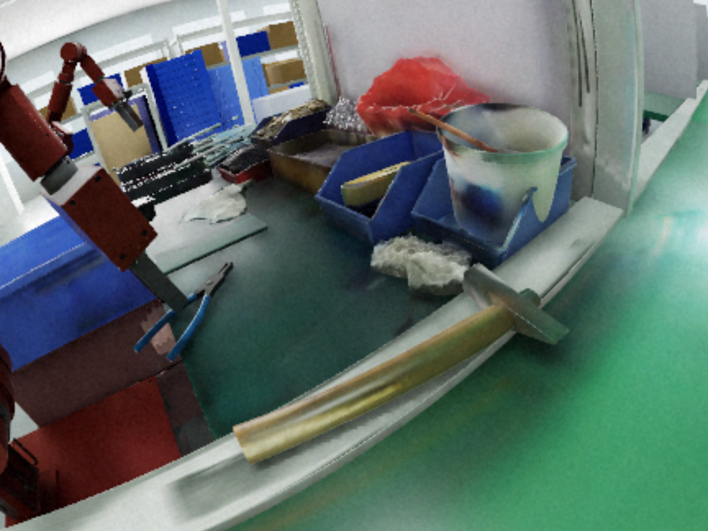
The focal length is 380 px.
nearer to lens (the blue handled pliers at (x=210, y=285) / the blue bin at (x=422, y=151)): The blue handled pliers
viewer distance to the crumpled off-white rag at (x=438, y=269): 367 mm
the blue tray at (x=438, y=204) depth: 469 mm
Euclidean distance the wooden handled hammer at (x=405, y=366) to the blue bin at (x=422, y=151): 410 mm
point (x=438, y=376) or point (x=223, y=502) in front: Point (x=223, y=502)
